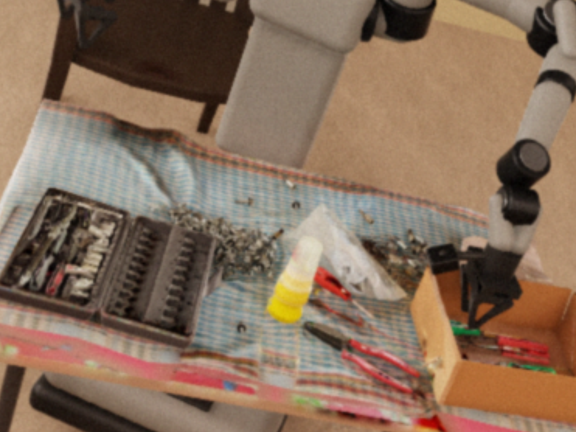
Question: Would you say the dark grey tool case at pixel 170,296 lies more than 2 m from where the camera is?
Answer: nope

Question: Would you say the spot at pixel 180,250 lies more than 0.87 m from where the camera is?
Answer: yep

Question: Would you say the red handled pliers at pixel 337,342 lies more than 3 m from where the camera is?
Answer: nope

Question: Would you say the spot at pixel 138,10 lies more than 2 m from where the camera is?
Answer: yep

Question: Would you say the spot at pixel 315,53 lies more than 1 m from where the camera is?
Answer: yep

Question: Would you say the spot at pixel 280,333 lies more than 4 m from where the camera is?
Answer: nope

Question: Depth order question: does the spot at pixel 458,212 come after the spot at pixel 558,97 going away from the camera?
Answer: yep

